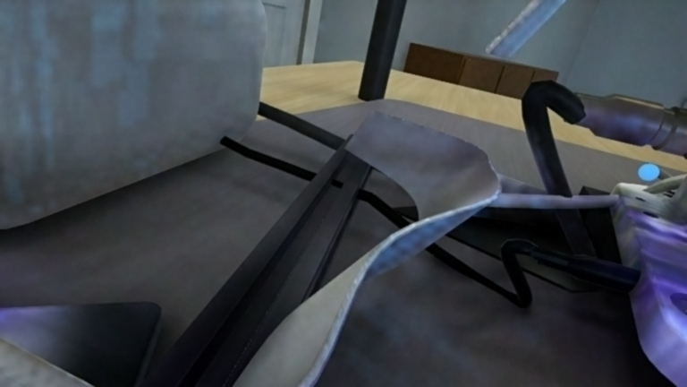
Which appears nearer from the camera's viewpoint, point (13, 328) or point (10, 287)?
point (13, 328)

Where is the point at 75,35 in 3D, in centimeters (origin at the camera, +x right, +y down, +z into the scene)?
(-7.6, -4.5, 11.1)

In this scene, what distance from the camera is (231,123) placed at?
7.96 inches

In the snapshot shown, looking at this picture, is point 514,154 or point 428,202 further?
point 514,154

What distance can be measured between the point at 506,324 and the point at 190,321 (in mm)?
104

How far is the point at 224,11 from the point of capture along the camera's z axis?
0.564 feet

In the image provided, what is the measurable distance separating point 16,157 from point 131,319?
2.22 inches

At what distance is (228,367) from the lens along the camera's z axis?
82 mm

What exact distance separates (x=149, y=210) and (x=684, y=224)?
216 millimetres

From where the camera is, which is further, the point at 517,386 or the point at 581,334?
the point at 581,334

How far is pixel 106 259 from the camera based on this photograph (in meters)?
0.13

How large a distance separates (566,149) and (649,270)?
0.39 meters

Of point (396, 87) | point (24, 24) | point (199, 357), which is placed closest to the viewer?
point (199, 357)

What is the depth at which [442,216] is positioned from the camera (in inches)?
3.47

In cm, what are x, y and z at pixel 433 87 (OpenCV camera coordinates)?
(20.6, -24.3, 89.8)

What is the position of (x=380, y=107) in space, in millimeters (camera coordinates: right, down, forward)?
(44, -101, 465)

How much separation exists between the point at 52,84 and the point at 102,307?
63mm

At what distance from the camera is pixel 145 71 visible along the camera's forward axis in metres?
0.14

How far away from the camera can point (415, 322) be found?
0.13m

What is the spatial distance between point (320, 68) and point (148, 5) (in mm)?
700

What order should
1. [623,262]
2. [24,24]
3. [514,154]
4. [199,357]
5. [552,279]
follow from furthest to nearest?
[514,154], [552,279], [623,262], [24,24], [199,357]

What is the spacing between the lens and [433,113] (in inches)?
19.78

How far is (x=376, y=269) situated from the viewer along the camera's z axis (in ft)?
0.36
